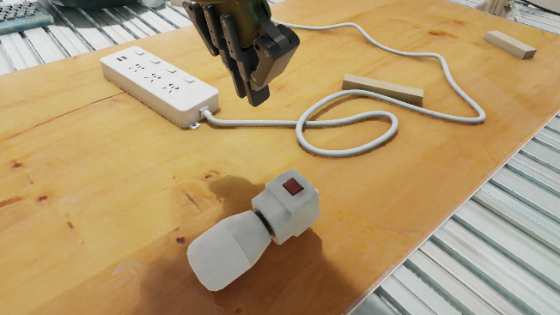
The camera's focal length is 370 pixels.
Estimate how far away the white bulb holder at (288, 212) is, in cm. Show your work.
True size ≈ 5.7 cm
Opposite edges: (271, 180), (304, 229)
Size in pixels = √((304 - 271)² + (229 - 180)²) = 59 px
Depth = focal length × true size / size in pixels = 370 × 5.7 / 59 = 35.7 cm
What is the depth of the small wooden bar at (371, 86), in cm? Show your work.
True size ≈ 12.0 cm
Opposite edges: (342, 80), (422, 98)
Size in pixels = √((422 - 342)² + (98 - 80)²) = 82 px
Depth = focal length × true size / size in pixels = 370 × 12.0 / 82 = 54.1 cm
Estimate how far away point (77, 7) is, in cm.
85.6
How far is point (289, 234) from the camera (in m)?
0.343
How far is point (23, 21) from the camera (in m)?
0.750
